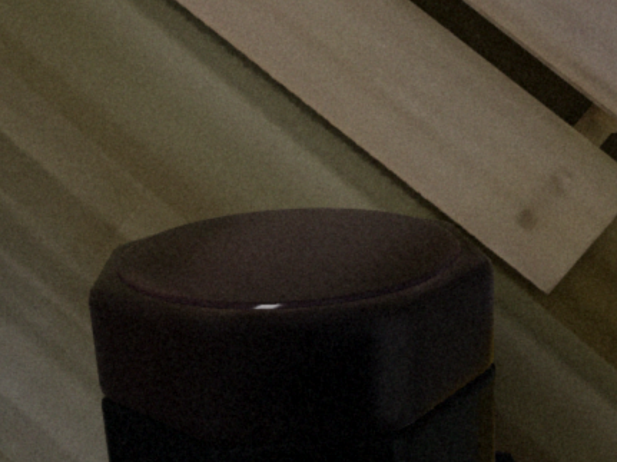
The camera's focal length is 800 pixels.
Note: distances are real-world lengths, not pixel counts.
A straight line from the spot at column 136, row 273 to the spot at column 236, row 392 would be 3 cm long.
The scene depth at the spot at column 576, row 45 is 26 cm.
The distance between the lens and the spot at column 136, row 273 is 14 cm.
The estimated depth of the spot at column 146, row 441 from the camera is 13 cm.
From the lens, the spot at column 236, row 392 is about 12 cm away.
